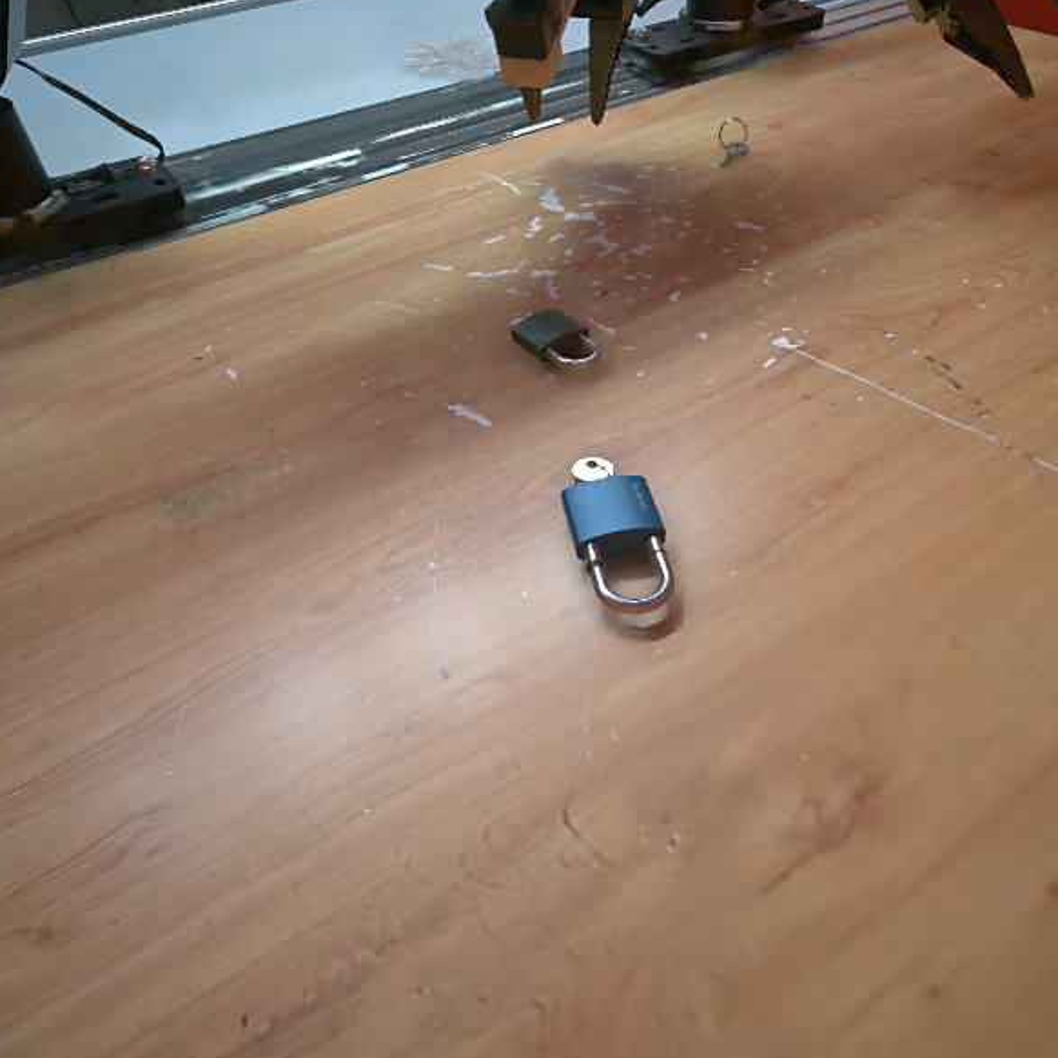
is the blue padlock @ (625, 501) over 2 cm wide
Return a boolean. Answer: true
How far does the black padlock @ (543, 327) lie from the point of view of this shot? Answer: about 45.3 cm
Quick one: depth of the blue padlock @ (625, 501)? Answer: about 35.4 cm
